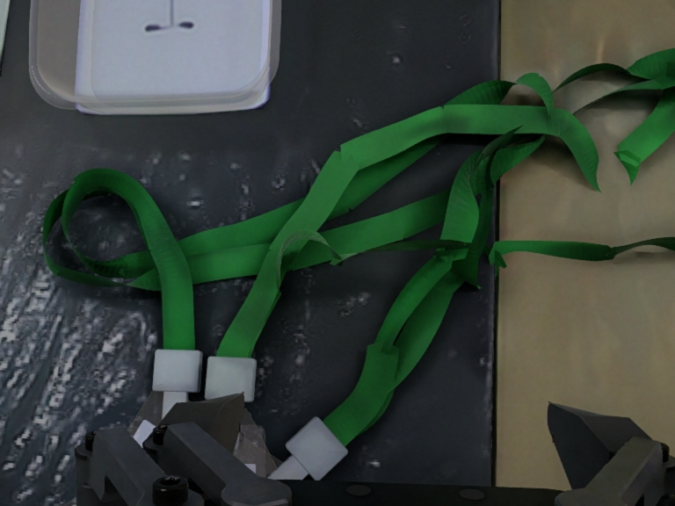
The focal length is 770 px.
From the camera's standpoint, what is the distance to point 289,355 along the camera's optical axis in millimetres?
357

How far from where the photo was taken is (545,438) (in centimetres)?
34.6

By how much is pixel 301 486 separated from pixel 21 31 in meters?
0.34

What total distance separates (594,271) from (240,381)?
0.17m

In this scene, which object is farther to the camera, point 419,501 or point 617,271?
point 617,271

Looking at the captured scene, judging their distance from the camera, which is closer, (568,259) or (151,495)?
(151,495)

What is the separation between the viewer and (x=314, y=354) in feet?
1.17

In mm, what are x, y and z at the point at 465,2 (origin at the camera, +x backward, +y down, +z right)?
(-397, -130, 66)

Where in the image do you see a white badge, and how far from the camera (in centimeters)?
(307, 454), 33.0 centimeters

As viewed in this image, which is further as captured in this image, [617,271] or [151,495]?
[617,271]

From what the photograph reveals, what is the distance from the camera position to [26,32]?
0.40m

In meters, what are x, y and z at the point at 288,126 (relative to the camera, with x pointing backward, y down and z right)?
(-0.383, -0.063, -0.024)

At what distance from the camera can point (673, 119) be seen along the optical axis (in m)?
0.37

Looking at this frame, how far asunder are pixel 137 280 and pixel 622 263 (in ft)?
0.75

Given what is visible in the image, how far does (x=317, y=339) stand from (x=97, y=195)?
12.9 cm

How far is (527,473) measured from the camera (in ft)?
1.12

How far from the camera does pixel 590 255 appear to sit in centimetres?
36.1

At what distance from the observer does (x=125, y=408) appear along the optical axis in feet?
1.16
